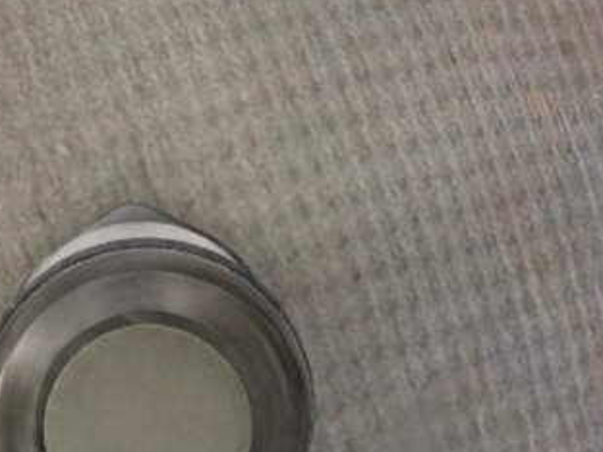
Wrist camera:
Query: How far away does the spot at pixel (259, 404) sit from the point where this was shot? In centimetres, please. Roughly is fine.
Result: 11 cm
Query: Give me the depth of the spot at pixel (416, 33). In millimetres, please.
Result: 228 mm
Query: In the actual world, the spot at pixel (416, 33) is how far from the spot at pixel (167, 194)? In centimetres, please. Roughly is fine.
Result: 10 cm
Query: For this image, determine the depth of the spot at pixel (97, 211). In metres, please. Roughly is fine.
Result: 0.20 m
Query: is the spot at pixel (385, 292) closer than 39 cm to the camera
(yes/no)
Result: Yes
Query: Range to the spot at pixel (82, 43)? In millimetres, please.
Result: 204 mm
